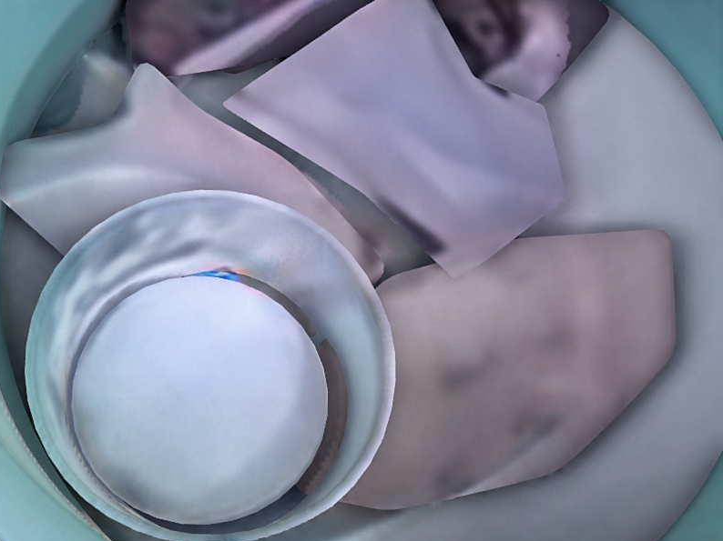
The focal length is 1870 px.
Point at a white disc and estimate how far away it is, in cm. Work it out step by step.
Location: (218, 417)
Edges: (84, 348), (315, 453)
Span in pixels = √((315 - 84)² + (453 - 348)²) = 254 px
Actual span ≈ 8.2 cm
Depth = focal length × actual span / span in pixels = 1870 × 8.2 / 254 = 60.4 cm
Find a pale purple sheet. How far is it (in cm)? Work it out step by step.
Location: (499, 164)
Edges: (314, 40), (518, 234)
Span in pixels = √((518 - 314)² + (234 - 40)²) = 282 px
Actual span ≈ 9.6 cm
Depth = focal length × actual span / span in pixels = 1870 × 9.6 / 282 = 63.7 cm
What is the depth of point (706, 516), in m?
0.586
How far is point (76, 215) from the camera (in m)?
0.639
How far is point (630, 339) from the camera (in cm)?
63.0
